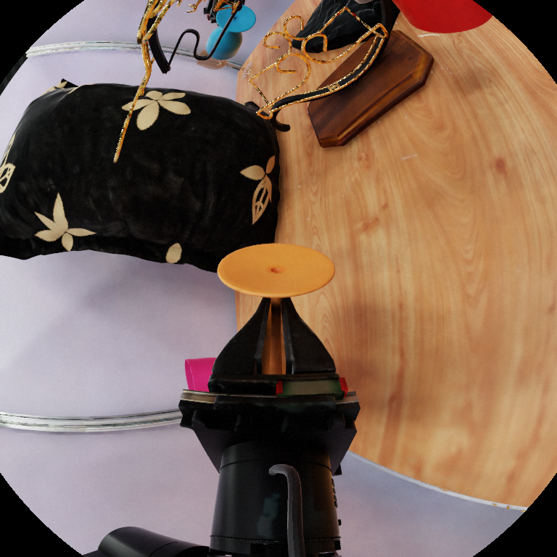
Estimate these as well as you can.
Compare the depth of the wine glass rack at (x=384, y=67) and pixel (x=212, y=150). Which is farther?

Pixel (x=212, y=150)

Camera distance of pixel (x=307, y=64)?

0.170 m

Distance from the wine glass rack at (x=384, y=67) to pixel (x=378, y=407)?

0.431 m

